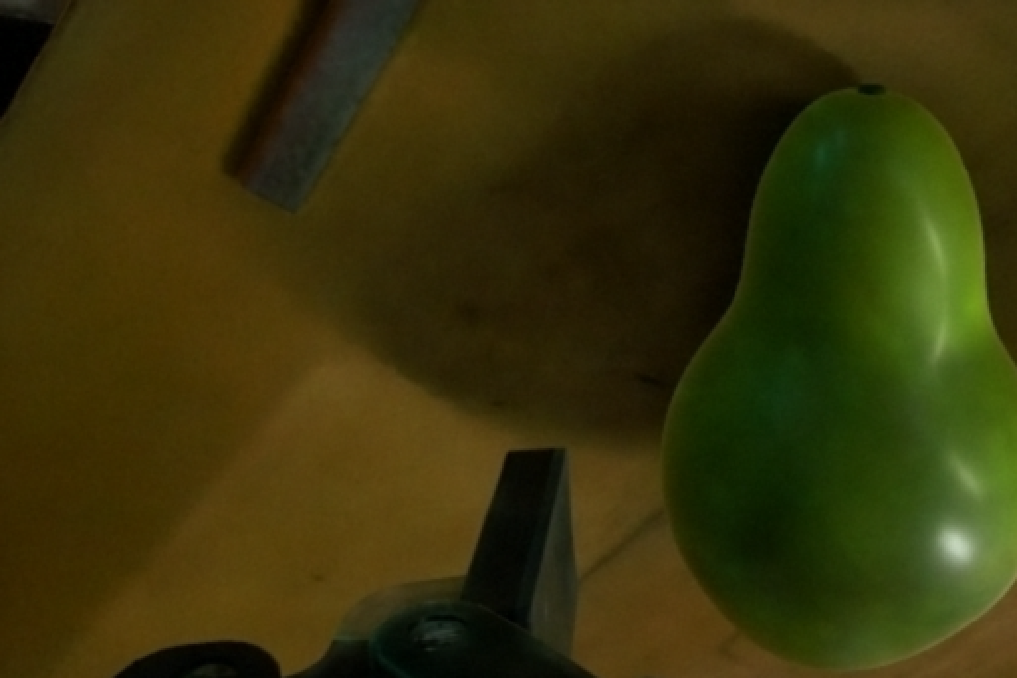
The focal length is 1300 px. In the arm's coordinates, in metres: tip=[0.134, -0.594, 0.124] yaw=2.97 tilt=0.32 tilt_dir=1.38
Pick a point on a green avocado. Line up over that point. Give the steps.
Green avocado: pixel (891, 435)
Where the gripper would land: (876, 326)
Offset right in the picture ≈ 0.001 m
Offset up in the picture ≈ -0.011 m
Picture right, in the arm's axes = (cos(yaw), sin(yaw)) = (cos(2.97), sin(2.97)) = (-0.985, 0.171)
Picture up, in the arm's axes = (-sin(yaw), cos(yaw)) = (-0.171, -0.985)
Move = offset right * picture right + offset up * picture up = 0.001 * (-0.985, 0.171) + (-0.011) * (-0.171, -0.985) = (0.001, 0.011) m
New position = tip + move = (0.134, -0.594) + (0.001, 0.011) = (0.135, -0.583) m
Length of the move = sqrt(0.001^2 + 0.011^2) = 0.011 m
Lined up already (within 0.02 m)? 0.011 < 0.02, so yes
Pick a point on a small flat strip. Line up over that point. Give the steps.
Small flat strip: pixel (334, 72)
Where the gripper would land: (876, 326)
Offset right in the picture ≈ -0.082 m
Offset up in the picture ≈ 0.026 m
Picture right, in the arm's axes = (cos(yaw), sin(yaw)) = (cos(2.97), sin(2.97)) = (-0.985, 0.171)
Picture up, in the arm's axes = (-sin(yaw), cos(yaw)) = (-0.171, -0.985)
Move = offset right * picture right + offset up * picture up = -0.082 * (-0.985, 0.171) + 0.026 * (-0.171, -0.985) = (0.076, -0.040) m
New position = tip + move = (0.134, -0.594) + (0.076, -0.040) = (0.210, -0.634) m
Length of the move = sqrt(0.076^2 + (-0.040)^2) = 0.086 m
Lined up already (within 0.02 m)? 0.086 >= 0.02, so no
